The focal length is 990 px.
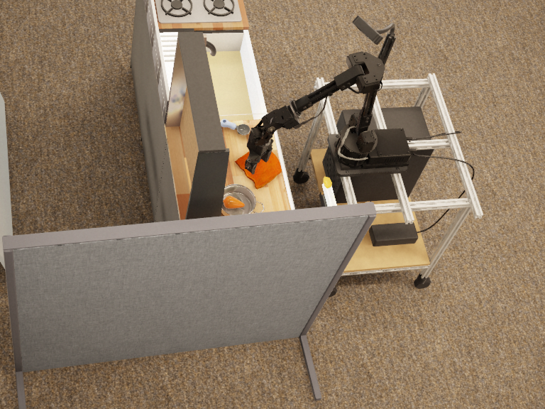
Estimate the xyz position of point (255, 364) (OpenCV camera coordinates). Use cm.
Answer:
(-4.9, 46.7, 289.8)

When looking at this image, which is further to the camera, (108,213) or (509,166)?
(509,166)

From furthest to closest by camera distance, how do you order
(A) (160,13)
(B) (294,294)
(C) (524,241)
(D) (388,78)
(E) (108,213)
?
(D) (388,78) > (C) (524,241) > (E) (108,213) > (A) (160,13) > (B) (294,294)

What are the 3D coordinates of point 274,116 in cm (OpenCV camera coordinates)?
(0.4, -21.2, 240.1)

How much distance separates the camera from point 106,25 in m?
3.489

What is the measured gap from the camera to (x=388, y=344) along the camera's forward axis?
3.010 metres

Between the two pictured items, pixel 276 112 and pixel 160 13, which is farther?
pixel 160 13

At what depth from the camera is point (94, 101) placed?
3.303 meters

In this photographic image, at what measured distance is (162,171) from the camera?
110.67 inches

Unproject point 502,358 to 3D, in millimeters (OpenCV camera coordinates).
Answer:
(705, 472, 3054)

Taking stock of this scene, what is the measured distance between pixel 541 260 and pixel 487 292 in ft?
0.805

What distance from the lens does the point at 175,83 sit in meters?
2.496

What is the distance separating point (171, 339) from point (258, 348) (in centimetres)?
29.1

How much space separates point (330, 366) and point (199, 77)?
3.489 ft

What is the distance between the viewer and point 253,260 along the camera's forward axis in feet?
7.873

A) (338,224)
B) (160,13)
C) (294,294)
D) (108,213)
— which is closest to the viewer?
(338,224)

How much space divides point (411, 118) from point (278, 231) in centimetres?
81.5

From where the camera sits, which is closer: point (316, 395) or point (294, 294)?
point (294, 294)

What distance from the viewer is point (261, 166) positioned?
8.571ft

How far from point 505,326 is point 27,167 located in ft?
5.187

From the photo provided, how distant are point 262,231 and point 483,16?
6.419 ft

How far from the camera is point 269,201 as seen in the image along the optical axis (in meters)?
2.574

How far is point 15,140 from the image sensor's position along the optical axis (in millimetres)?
3165
